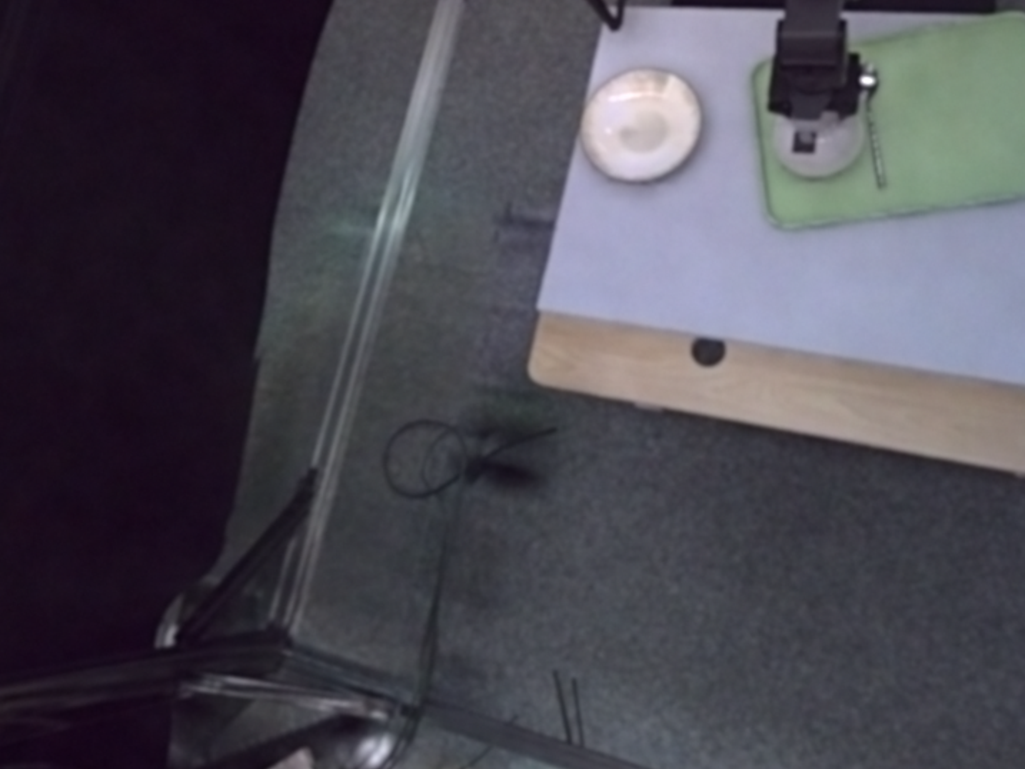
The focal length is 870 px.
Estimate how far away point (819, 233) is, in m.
1.166
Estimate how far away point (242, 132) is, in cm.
213.4
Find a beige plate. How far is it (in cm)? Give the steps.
Location: (659, 119)
Edges: (580, 125), (701, 125)
Size in pixels = 701 − 580 = 121 px
True size ≈ 17.9 cm
Depth = focal length × true size / size in pixels = 870 × 17.9 / 121 = 128.7 cm
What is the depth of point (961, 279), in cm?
109.3
